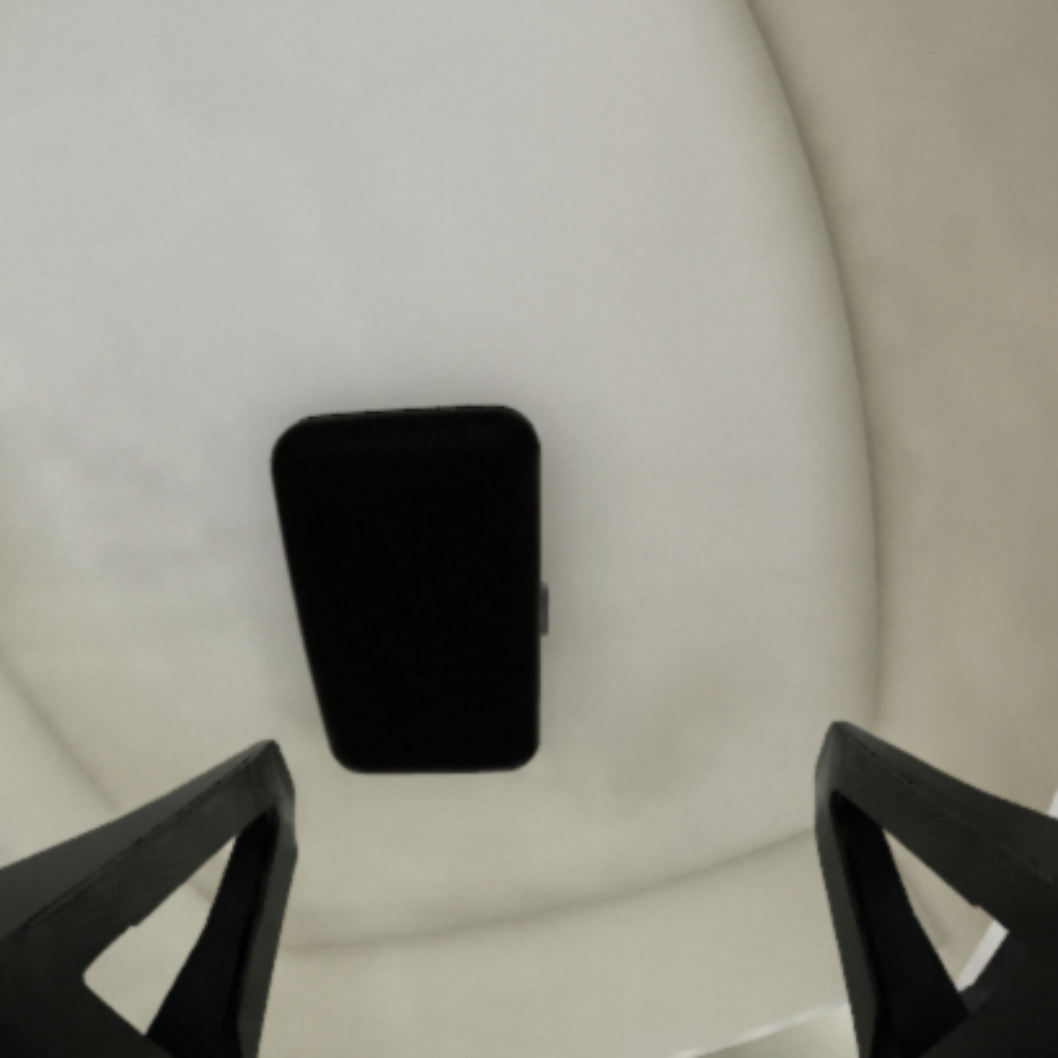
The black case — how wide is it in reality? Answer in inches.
2.6
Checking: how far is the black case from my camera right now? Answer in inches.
5.5
